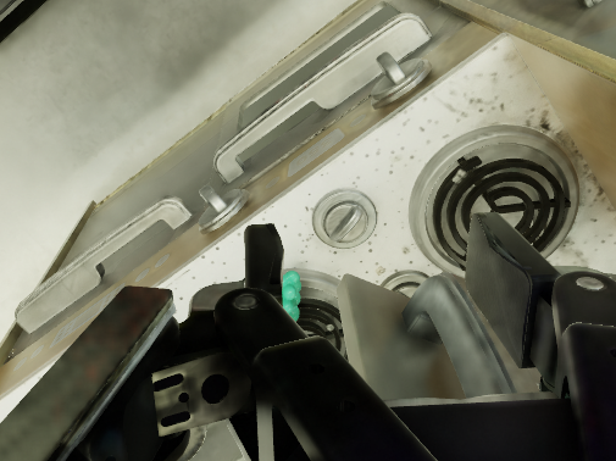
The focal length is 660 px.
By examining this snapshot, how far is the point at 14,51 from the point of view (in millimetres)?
1011

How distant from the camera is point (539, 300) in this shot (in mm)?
134

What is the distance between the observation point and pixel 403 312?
0.886 feet

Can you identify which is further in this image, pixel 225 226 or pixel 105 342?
pixel 225 226

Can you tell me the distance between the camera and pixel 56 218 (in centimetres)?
113.8

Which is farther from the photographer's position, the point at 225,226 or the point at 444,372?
the point at 225,226

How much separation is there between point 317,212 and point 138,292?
422mm

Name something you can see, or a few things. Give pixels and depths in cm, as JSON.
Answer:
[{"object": "oven knob", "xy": [381, 89], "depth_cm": 54.7}, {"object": "hob knob", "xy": [348, 215], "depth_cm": 53.0}]

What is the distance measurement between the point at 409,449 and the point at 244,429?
5.0 cm

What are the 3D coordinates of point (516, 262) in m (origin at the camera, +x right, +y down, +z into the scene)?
(0.043, 0.007, 0.140)

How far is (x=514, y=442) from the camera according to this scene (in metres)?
0.09

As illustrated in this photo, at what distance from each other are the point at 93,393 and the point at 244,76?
1004 mm

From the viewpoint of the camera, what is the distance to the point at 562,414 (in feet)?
0.31

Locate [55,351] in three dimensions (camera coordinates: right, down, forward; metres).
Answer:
(-0.246, 0.118, 0.620)

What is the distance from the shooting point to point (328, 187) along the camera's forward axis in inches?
21.02

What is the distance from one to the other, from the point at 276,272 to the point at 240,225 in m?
0.41

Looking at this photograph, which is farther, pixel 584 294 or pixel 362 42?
pixel 362 42

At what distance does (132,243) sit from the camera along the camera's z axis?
762 millimetres
